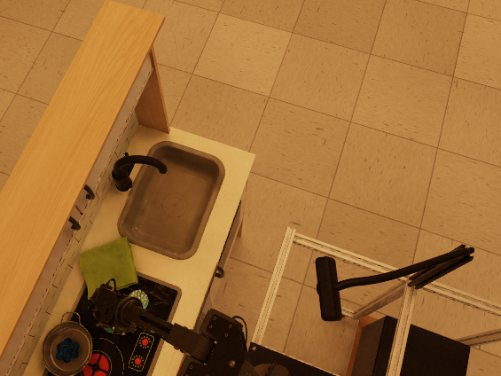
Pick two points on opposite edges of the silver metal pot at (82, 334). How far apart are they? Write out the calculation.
Physical size ≈ 9.7 cm
Opposite edges: (48, 331), (86, 365)
Size in the image = √((86 - 48)² + (365 - 331)²) = 51 px
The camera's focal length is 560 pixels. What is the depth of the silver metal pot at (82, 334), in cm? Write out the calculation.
Distance = focal length × physical size / size in the image = 560 × 9.7 / 51 = 106.5 cm
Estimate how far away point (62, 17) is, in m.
2.295
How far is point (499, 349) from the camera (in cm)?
165.8
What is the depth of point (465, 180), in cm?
188.8
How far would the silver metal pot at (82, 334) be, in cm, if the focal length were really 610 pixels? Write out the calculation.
Distance = focal length × physical size / size in the image = 610 × 9.7 / 51 = 116.0 cm
